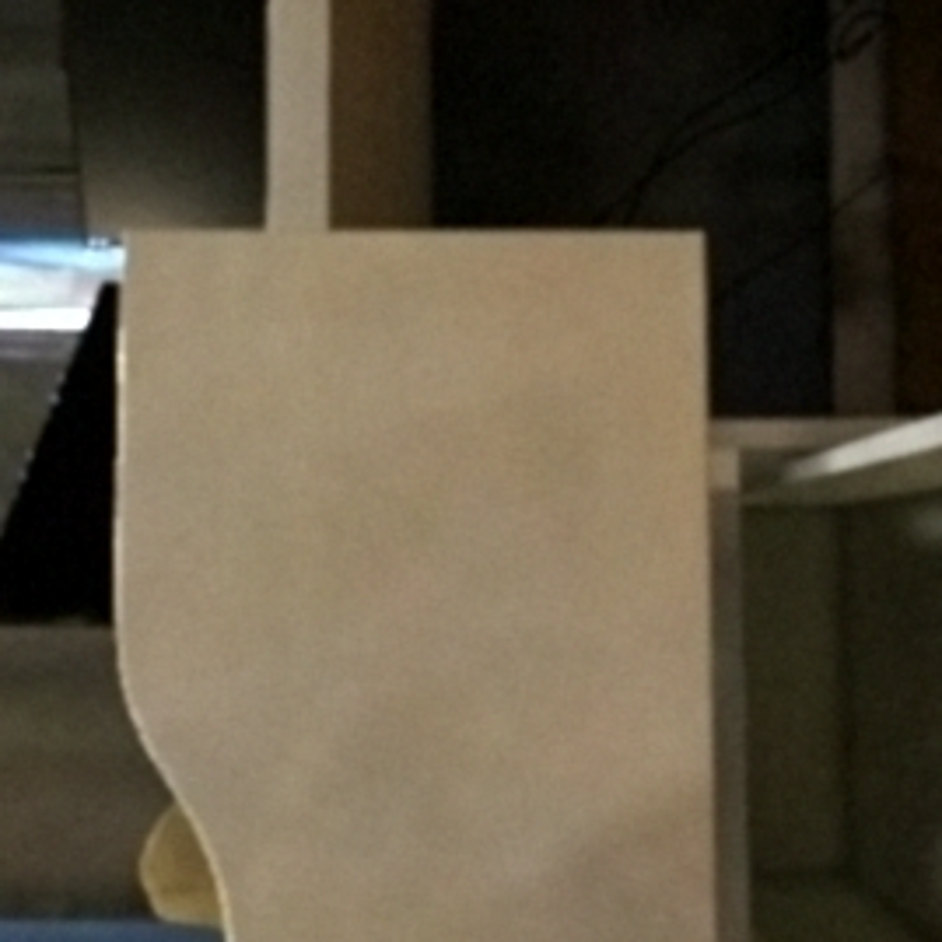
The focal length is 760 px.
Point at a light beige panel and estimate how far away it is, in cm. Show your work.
Pixel: (341, 695)
Endpoints: (182, 806), (714, 796)
Size in pixels = √((714 − 182)² + (806 − 796)²) = 532 px
Actual size ≈ 9.1 cm
Distance = focal length × actual size / size in pixels = 760 × 9.1 / 532 = 13.0 cm
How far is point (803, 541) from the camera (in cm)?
60.5
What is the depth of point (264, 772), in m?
0.129
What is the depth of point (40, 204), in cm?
106.9
